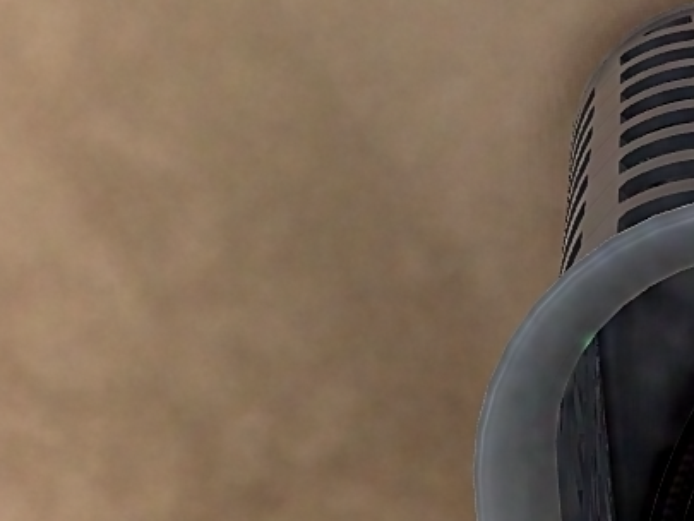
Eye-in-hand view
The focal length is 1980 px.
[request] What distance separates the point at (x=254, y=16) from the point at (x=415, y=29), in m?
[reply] Close to 0.023 m.
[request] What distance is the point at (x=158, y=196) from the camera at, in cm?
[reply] It's about 29.0 cm away.
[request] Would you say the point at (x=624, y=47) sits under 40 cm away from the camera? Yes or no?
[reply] Yes.
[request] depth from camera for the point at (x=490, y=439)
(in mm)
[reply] The camera is 156 mm from the point at (x=490, y=439).
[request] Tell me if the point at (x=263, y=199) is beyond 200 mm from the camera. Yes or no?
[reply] Yes.
